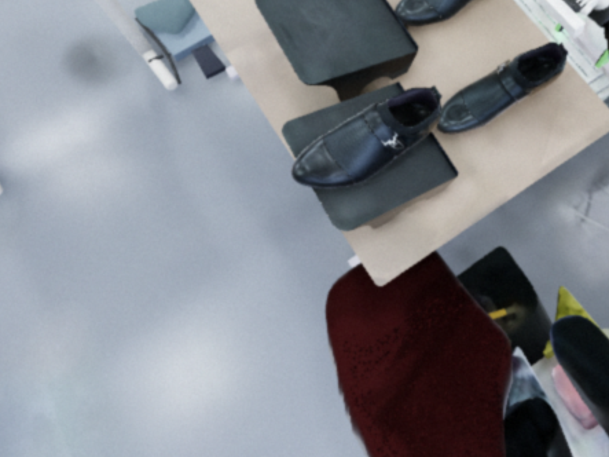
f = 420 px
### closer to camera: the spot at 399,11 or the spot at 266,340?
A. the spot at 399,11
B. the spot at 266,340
A

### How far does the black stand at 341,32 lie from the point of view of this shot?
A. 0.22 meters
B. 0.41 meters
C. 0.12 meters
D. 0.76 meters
D

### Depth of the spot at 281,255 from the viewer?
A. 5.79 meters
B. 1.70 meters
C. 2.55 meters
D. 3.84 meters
B

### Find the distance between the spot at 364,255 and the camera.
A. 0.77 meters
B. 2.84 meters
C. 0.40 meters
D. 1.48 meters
A

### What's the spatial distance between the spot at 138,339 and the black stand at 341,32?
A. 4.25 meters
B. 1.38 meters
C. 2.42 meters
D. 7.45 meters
B

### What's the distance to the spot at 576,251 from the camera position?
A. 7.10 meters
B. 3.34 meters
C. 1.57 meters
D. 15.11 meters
C

